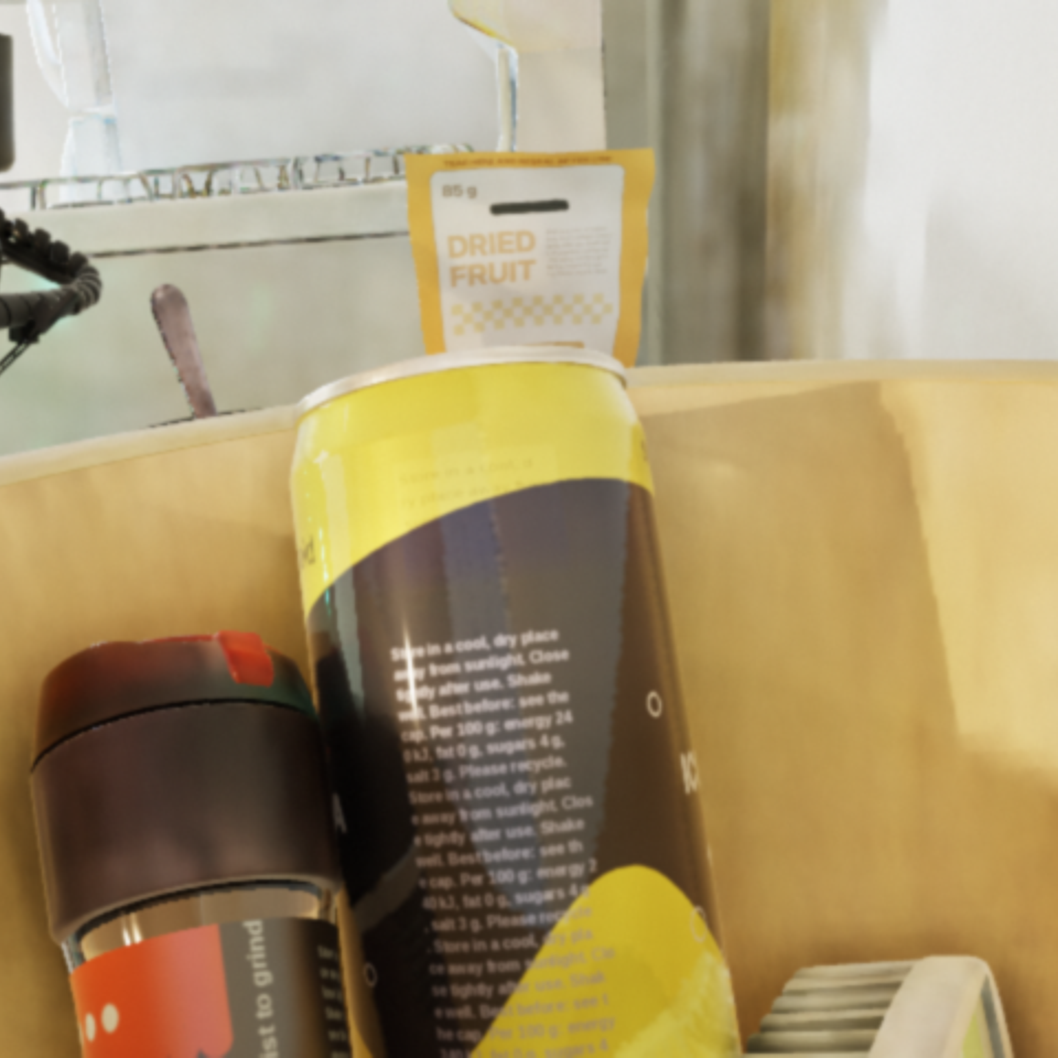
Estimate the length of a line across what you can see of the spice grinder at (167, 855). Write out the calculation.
Actual size ≈ 3.9 cm
Edge pixels: (42, 867), (337, 839)
Apparent size = sqrt((337 - 42)^2 + (867 - 839)^2) = 296 px
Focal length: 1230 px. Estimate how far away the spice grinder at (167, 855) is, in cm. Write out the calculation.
Depth = focal length * actual size / apparent size = 1230 * 3.9 / 296 = 16.2 cm
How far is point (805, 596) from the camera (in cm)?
22.1
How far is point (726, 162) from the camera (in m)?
1.342
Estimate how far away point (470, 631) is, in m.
0.167
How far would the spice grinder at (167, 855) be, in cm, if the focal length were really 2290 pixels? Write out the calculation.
Depth = focal length * actual size / apparent size = 2290 * 3.9 / 296 = 30.2 cm
